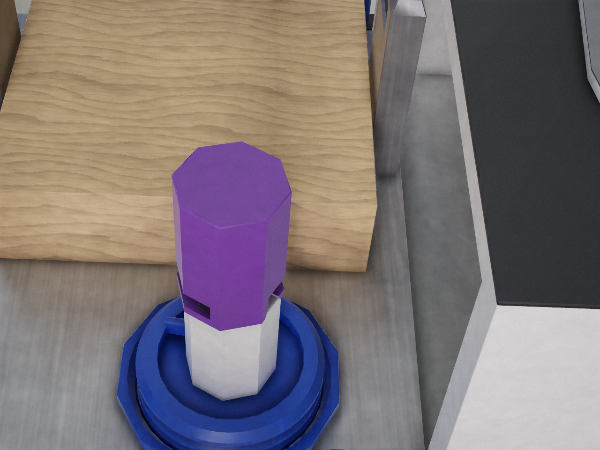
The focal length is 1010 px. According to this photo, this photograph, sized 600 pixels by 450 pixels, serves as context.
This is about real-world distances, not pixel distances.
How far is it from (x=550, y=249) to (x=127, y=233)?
16.2cm

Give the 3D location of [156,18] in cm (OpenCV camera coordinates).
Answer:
(-5.3, -7.6, 37.2)

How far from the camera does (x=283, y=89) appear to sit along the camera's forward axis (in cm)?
35.0

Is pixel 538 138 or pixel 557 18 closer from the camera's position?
pixel 538 138

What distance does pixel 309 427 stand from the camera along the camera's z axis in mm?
302

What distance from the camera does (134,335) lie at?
0.317 metres

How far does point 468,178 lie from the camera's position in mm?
231

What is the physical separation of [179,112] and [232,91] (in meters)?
0.021

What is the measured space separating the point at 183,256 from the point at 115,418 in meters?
0.077

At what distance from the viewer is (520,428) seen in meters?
0.236

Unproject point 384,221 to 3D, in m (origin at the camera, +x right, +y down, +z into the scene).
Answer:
(0.030, -0.001, 0.359)

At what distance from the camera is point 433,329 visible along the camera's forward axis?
36.1 centimetres

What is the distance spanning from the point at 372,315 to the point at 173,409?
79 millimetres

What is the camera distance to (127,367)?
0.309 metres

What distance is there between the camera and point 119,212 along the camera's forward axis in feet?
1.052

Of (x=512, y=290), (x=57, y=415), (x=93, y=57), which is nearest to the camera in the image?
(x=512, y=290)

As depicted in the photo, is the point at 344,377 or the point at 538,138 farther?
the point at 344,377

